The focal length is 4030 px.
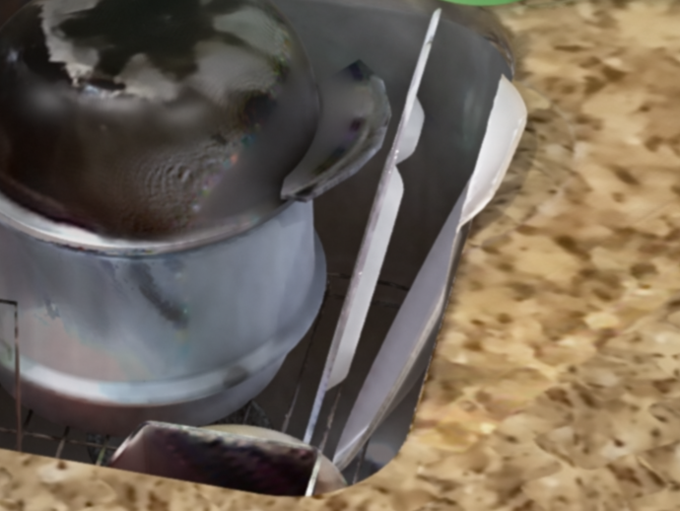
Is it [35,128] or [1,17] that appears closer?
[35,128]

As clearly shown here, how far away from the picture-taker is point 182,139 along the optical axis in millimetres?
2291

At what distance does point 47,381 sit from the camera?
7.766 feet

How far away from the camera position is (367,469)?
2.440 m

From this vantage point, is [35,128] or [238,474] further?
[35,128]

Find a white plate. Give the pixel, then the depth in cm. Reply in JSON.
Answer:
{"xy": [412, 356], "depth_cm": 223.1}

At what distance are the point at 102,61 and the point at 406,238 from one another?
0.303 m

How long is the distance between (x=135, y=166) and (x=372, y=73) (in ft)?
0.642

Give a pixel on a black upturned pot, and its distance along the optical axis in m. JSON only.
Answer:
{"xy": [90, 74], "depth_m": 2.303}

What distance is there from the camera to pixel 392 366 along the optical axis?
2413 millimetres

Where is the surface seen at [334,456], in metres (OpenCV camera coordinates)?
(-0.003, 0.119, 2.381)

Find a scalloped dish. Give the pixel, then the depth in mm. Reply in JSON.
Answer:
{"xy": [387, 212], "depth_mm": 2317}

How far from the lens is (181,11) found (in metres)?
2.351

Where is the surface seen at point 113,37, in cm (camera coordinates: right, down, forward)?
(-13.1, -12.6, 232.9)

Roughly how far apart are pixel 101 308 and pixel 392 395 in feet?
0.644

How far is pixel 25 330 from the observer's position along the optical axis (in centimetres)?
236.4

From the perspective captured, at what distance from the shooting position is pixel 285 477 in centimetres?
214.9

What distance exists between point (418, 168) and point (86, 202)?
0.905ft

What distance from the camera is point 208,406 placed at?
239.8cm

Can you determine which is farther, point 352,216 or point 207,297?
point 352,216
